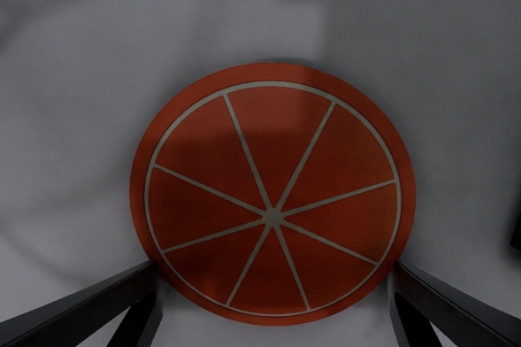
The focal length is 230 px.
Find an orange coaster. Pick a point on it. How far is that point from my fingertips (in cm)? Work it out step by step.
Where the fingertips would meet: at (274, 273), depth ~ 9.0 cm
Orange coaster: at (233, 182), depth ~ 7.7 cm
Forward = object depth - fingertip depth = 7.7 - 9.0 = -1.3 cm
Right of the fingertips ~ -1.3 cm
Down from the fingertips ~ -3.5 cm
Straight-line distance = sqrt(forward**2 + right**2 + down**2) = sqrt((-1.3)**2 + (-1.3)**2 + (-3.5)**2) = 4.0 cm
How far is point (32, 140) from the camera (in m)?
0.083
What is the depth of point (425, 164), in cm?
8.5
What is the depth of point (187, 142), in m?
0.073
